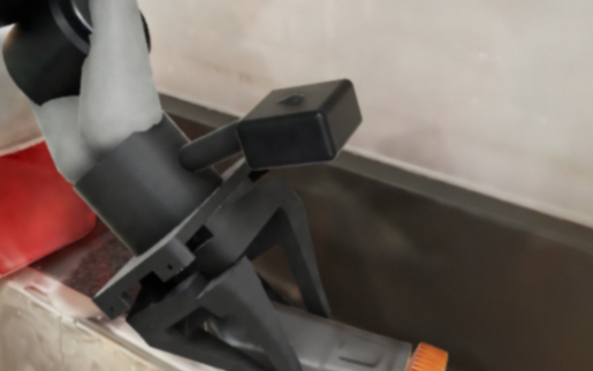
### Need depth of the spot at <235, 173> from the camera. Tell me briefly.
426 mm or so.

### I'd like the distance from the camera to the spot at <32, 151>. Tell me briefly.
Maybe 539 mm.

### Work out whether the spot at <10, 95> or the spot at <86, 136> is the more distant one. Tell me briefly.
The spot at <10, 95>, I'd say.

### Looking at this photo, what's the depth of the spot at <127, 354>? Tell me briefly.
Estimated at 515 mm.

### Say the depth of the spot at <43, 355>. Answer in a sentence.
That's 573 mm.

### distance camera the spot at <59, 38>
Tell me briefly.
Roughly 410 mm from the viewpoint.

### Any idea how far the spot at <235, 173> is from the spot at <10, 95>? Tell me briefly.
roughly 173 mm

